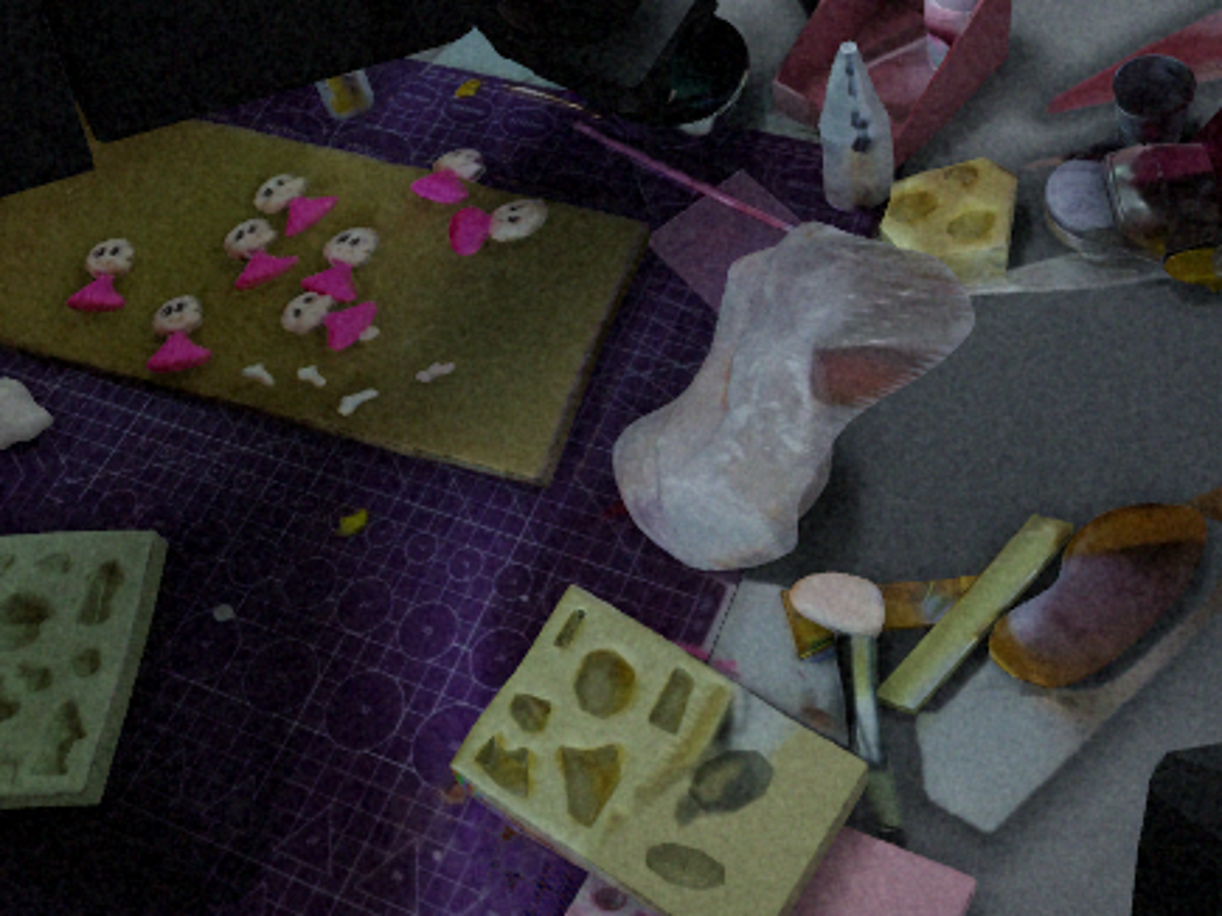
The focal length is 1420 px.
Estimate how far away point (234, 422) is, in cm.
65.3
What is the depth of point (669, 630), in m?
0.566
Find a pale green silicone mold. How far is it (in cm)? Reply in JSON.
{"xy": [21, 715], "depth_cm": 56.3}
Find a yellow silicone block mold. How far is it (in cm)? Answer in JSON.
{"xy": [675, 774], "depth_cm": 49.5}
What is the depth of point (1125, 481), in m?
0.581
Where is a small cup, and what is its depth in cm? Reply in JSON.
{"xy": [1144, 122], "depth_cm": 65.2}
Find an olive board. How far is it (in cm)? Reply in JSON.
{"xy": [512, 338], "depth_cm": 64.8}
